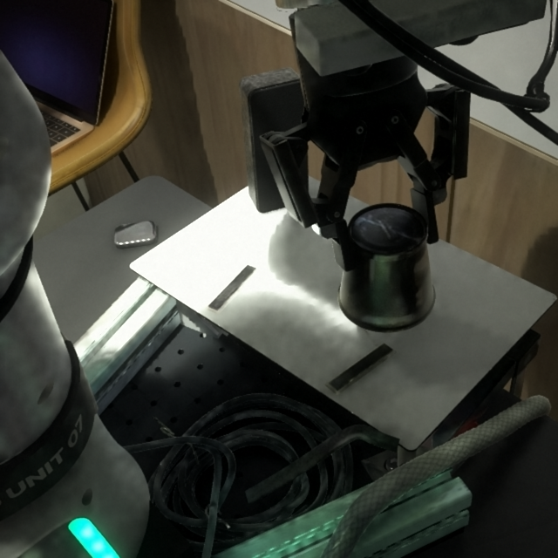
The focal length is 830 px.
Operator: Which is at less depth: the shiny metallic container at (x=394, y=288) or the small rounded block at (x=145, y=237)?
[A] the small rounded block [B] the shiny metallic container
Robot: B
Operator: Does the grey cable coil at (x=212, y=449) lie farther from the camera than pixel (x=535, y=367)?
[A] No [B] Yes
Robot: A
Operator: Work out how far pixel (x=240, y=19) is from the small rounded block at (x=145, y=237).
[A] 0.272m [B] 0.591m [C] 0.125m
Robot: B
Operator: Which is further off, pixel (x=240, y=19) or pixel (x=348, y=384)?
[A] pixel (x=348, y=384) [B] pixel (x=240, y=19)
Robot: B
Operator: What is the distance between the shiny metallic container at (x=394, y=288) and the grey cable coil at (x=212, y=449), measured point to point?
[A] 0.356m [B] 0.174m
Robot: B
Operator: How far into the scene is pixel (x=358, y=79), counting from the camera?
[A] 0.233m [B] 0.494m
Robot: B
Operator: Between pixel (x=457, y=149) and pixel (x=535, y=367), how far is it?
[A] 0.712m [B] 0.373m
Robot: A
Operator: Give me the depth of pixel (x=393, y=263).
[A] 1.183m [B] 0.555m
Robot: B
